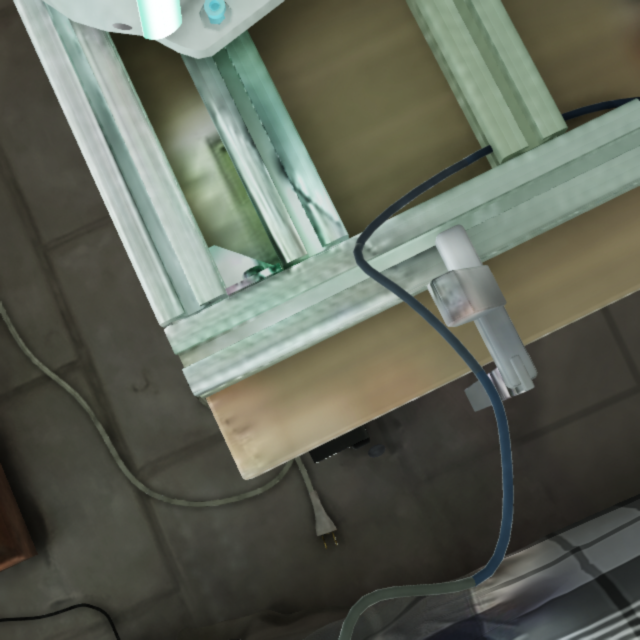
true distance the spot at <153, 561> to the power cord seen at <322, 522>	0.21 metres
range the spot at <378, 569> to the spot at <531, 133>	0.81 metres
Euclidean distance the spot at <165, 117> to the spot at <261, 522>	0.77 metres
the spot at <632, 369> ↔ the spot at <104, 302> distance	0.64 metres
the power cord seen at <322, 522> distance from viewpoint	1.28 metres
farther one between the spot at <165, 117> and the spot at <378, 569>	the spot at <378, 569>
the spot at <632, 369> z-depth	1.30 metres
